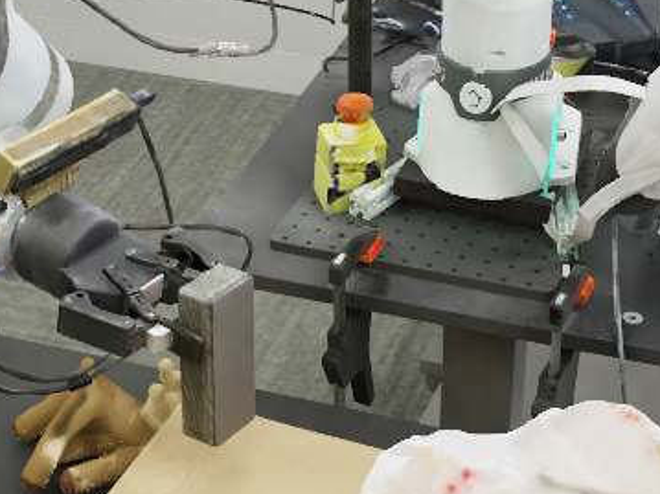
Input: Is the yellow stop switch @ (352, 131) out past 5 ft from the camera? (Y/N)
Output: Y
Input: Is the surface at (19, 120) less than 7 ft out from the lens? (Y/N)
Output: Y
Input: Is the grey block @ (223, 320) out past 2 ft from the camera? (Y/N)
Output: Y
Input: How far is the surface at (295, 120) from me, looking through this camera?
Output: 7.0 ft
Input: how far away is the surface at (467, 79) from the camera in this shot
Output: 6.0 ft
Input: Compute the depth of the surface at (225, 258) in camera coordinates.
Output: 6.2 ft
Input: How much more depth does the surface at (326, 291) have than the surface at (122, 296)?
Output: 1.7 ft
